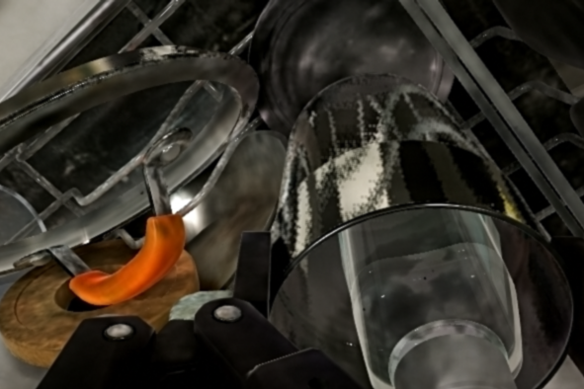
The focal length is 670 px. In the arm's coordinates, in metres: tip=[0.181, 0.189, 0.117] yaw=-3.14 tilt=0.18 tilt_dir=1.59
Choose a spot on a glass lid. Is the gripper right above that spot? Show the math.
Glass lid: pixel (102, 131)
Going straight down, the gripper lands at: (367, 135)
Offset right in the image ≈ -0.085 m
Offset up in the image ≈ 0.012 m
Image right, in the arm's axes = (cos(yaw), sin(yaw)) = (cos(-3.14), sin(-3.14)) = (-1.000, -0.002)
Image up, in the arm's axes = (-sin(yaw), cos(yaw)) = (0.002, -1.000)
Move = offset right * image right + offset up * image up = -0.085 * (-1.000, -0.002) + 0.012 * (0.002, -1.000) = (0.085, -0.012) m
New position = tip + move = (0.181, 0.189) + (0.085, -0.012) = (0.266, 0.177) m
Length of the move = sqrt(0.085^2 + (-0.012)^2) = 0.086 m
Lined up (within 0.02 m)? 0.086 >= 0.02, so no
